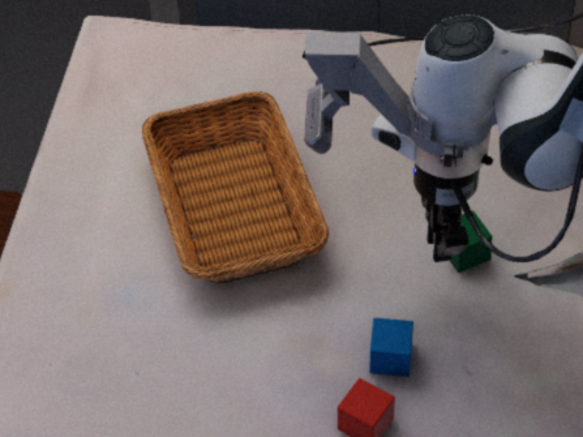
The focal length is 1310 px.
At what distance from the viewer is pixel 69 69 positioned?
198.5 cm

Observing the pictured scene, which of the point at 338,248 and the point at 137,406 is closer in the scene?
the point at 137,406

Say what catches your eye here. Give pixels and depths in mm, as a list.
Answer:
- brown wicker basket [241,221]: 1763 mm
- blue block [386,333]: 1587 mm
- red block [354,415]: 1514 mm

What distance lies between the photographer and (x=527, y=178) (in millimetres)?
1345

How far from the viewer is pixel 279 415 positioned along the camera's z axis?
5.168 feet

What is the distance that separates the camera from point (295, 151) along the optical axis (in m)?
1.764

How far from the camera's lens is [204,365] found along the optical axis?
1625 millimetres

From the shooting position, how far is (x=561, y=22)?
1544mm

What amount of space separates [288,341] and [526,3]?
4.176 ft

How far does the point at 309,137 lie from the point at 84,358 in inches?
17.08

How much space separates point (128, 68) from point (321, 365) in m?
0.615

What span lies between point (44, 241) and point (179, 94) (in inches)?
12.78

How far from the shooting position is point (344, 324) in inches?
65.32

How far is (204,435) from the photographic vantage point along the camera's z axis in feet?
5.121

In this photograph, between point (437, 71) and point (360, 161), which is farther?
point (360, 161)

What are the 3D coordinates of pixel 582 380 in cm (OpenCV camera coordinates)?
(35.1, 19.5, 159.6)

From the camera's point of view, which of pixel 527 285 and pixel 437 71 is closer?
pixel 437 71

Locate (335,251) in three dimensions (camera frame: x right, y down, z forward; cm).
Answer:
(5.9, 4.3, 173.6)
